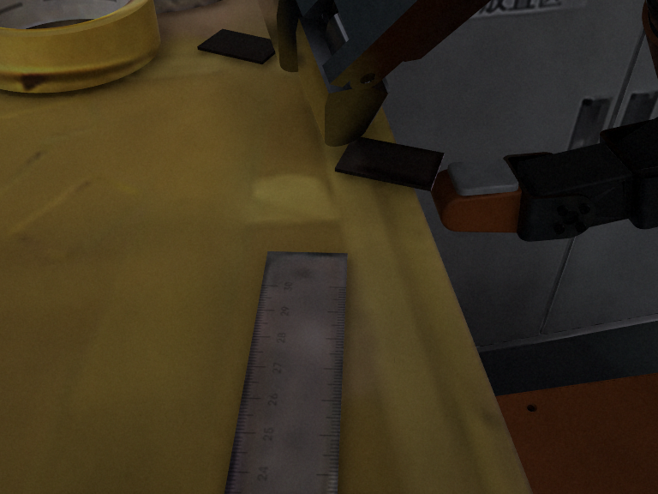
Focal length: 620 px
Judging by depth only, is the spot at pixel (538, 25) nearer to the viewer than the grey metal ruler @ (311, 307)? no
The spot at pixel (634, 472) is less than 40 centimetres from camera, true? no
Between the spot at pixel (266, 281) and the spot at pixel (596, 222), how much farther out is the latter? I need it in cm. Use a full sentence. From the viewpoint, the spot at pixel (596, 222) is farther than the spot at pixel (266, 281) by approximately 5 centimetres.
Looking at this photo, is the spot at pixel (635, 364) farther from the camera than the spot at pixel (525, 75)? yes
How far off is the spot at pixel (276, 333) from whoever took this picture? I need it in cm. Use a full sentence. The z-distance from the camera to the spot at pixel (276, 333) is 18 centimetres.
